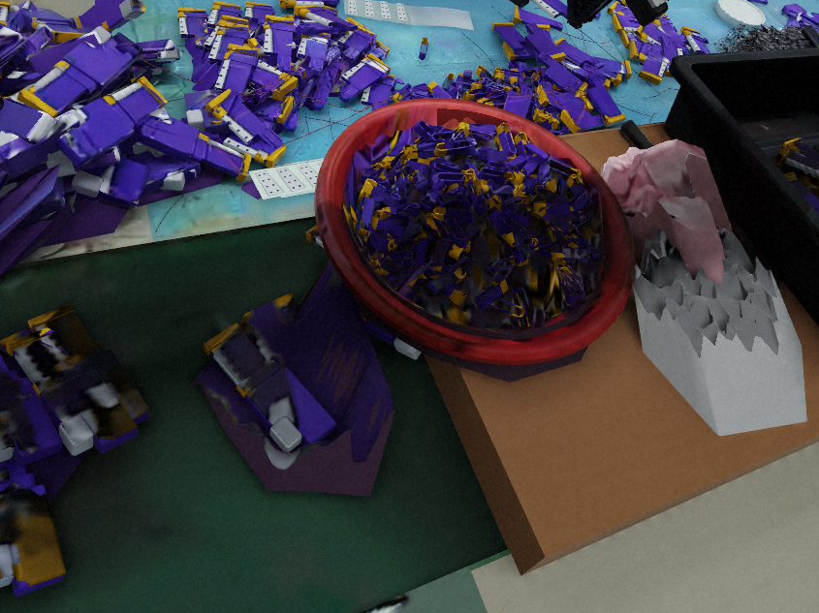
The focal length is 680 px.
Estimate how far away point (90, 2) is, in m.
0.88
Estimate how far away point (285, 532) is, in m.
0.54
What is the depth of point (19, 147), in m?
0.59
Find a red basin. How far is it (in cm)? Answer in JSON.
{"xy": [399, 319], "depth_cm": 56.9}
